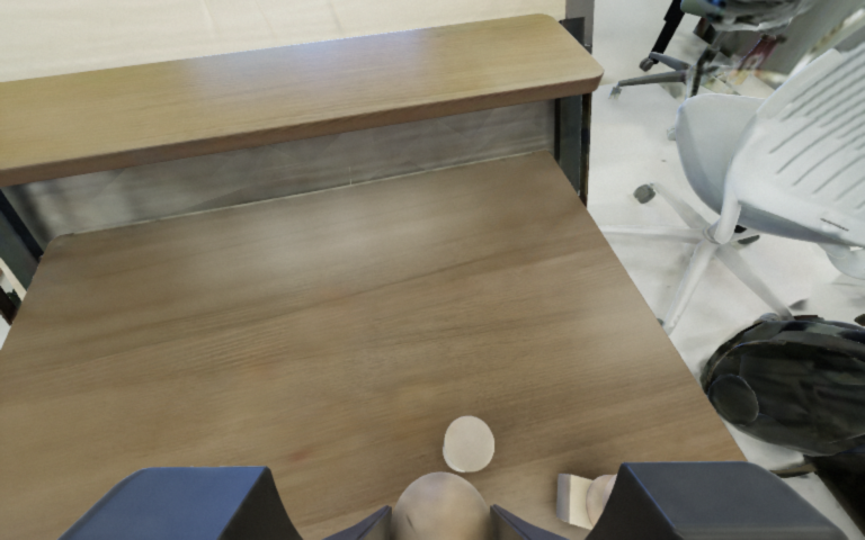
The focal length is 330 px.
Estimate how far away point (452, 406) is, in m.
0.287
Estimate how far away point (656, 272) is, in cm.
116.9
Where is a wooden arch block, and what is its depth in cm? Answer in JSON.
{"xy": [573, 502], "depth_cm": 22.7}
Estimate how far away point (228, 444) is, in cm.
27.4
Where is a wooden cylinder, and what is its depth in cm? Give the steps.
Location: (467, 456)
Endpoints: (443, 444), (494, 444)
Apparent span = 494 - 443 = 51 px
Actual span ≈ 3.0 cm
Distance from the camera = focal length * actual span / apparent span = 330 * 3.0 / 51 = 19.4 cm
